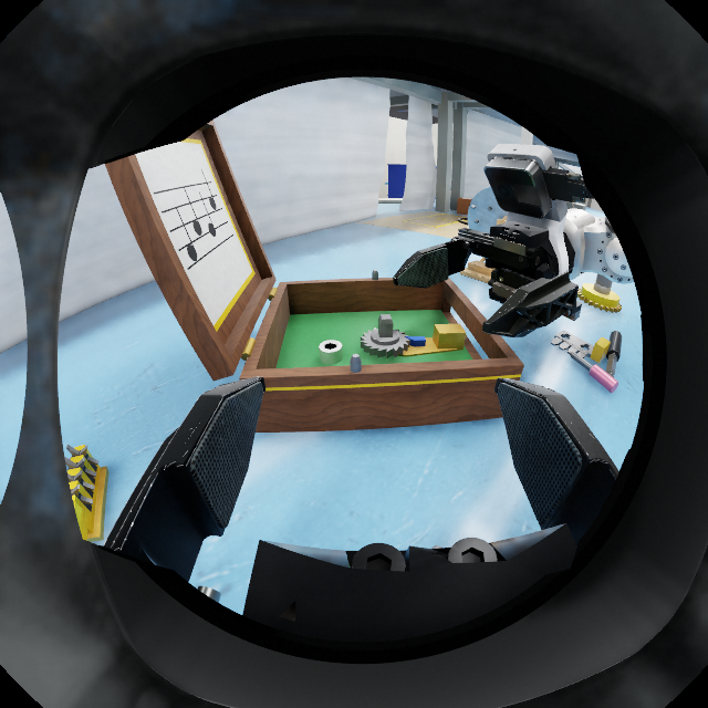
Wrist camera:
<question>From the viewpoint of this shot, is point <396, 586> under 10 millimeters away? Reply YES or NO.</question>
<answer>NO</answer>
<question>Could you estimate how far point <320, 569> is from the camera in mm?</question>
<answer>26 millimeters</answer>
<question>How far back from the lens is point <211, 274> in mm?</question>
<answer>189 millimeters</answer>
